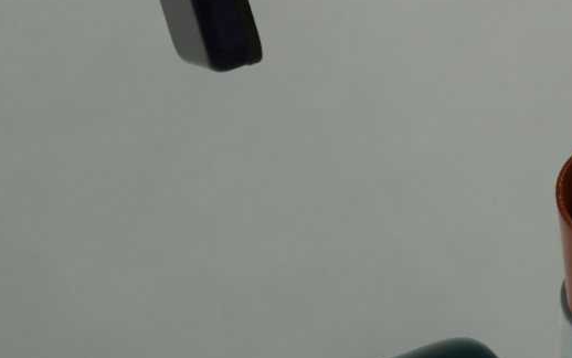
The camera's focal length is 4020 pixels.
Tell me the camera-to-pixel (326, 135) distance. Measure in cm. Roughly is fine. 78 cm
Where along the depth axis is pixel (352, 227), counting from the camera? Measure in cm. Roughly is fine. 77 cm
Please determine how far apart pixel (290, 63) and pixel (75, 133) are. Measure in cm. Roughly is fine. 5 cm
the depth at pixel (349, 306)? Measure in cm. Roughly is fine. 76 cm
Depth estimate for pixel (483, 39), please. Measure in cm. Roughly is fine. 80 cm
